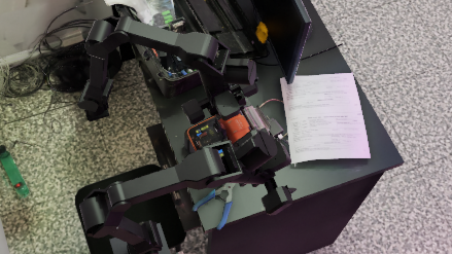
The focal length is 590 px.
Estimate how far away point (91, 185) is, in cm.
196.8
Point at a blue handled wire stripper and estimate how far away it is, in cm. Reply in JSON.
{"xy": [197, 207], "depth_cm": 158.0}
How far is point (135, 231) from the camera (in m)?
1.325
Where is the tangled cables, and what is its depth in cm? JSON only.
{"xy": [11, 70], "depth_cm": 266.2}
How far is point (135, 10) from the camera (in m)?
1.716
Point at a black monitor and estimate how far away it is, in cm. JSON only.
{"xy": [287, 13], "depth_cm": 154.0}
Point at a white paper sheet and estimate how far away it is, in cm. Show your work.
Location: (321, 105)
Edges: (287, 123), (362, 113)
Size in the image = √((362 − 287)² + (123 − 113)²) = 76 px
Actual size ≈ 21.5 cm
Distance = focal length × actual size / size in the image = 590 × 21.5 / 76 = 166.9 cm
